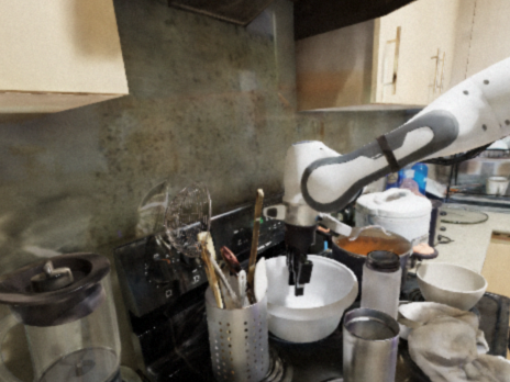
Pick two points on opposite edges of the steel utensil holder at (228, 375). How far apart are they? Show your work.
Real span ≈ 11.2 cm
Opposite edges: (209, 337), (268, 335)
Span in pixels = sqrt((268 - 209)^2 + (337 - 335)^2) = 59 px
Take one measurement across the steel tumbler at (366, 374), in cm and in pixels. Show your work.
Real span ≈ 7.4 cm
Opposite edges: (342, 374), (394, 374)
Span in pixels = 394 - 342 = 52 px
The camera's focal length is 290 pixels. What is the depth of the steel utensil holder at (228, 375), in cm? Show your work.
Distance = focal length * real span / span in pixels = 290 * 11.2 / 59 = 55.1 cm
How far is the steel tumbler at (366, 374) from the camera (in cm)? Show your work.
Distance = focal length * real span / span in pixels = 290 * 7.4 / 52 = 41.3 cm
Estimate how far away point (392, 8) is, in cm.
77.3
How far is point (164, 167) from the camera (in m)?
0.71
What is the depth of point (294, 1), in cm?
97.1
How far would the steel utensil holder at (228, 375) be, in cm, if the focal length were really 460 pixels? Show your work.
Distance = focal length * real span / span in pixels = 460 * 11.2 / 59 = 87.3 cm
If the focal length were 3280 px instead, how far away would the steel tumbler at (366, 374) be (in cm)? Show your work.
Distance = focal length * real span / span in pixels = 3280 * 7.4 / 52 = 466.8 cm
